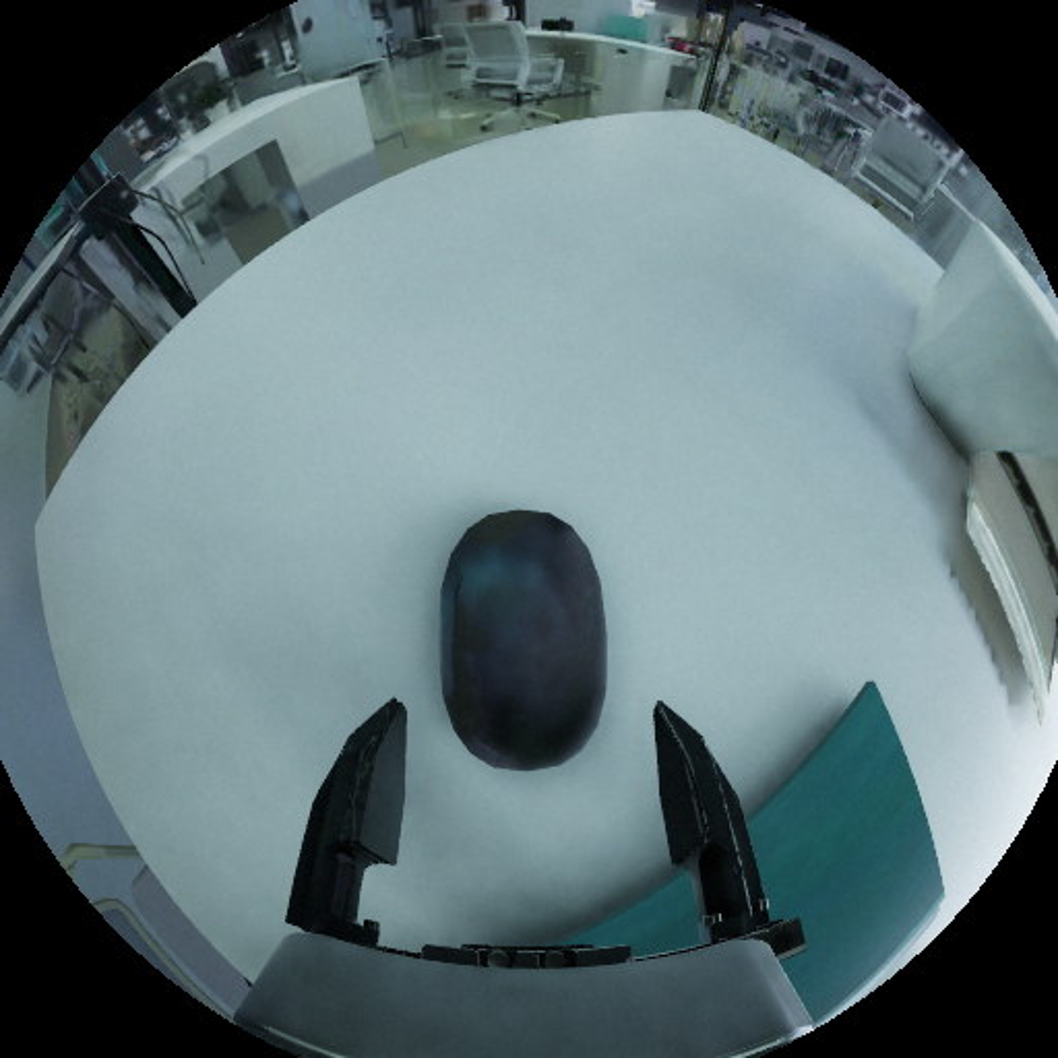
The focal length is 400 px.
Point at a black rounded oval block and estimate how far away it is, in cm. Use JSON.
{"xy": [496, 623], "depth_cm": 12.5}
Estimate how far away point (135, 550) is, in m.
0.168
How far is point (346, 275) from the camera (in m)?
0.227
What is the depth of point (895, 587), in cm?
16.3
